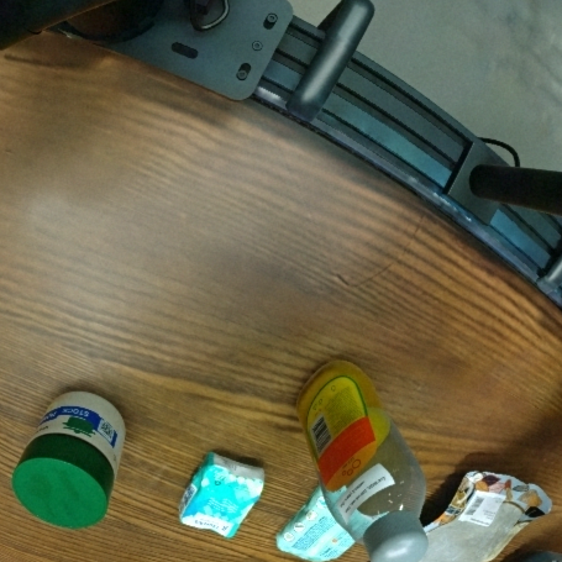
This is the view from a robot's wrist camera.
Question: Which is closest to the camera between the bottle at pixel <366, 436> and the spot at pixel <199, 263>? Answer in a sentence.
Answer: Looking at the bottle at pixel <366, 436> and the spot at pixel <199, 263>, the camera sits closer to the bottle at pixel <366, 436>.

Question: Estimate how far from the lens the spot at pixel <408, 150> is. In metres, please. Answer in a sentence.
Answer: The spot at pixel <408, 150> has a depth from the camera of 0.259 m.

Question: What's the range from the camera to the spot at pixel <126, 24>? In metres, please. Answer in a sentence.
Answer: The z-distance from the camera to the spot at pixel <126, 24> is 0.186 m.

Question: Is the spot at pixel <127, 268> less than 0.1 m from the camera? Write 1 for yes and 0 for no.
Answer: 0

